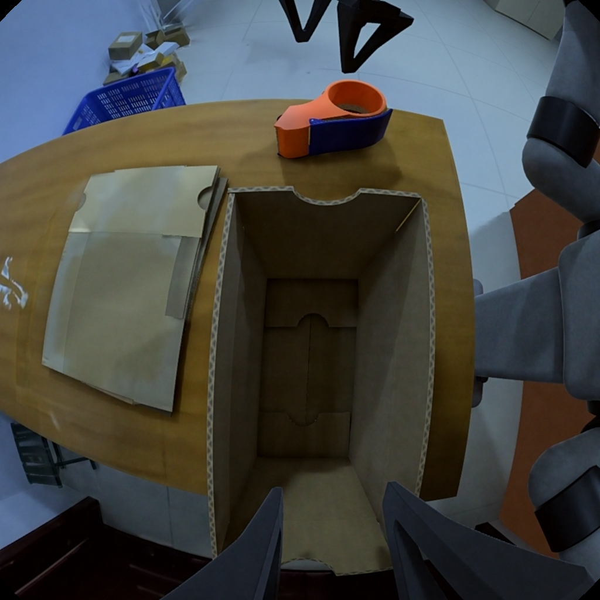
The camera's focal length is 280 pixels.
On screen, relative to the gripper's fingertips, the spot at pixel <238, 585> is lower.
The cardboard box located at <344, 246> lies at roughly 204 mm from the camera.
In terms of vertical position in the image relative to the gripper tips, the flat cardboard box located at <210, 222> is further up.
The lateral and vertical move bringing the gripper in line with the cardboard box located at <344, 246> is 20 mm right and 90 mm up.
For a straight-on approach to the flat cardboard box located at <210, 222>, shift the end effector 119 mm left and 125 mm up.
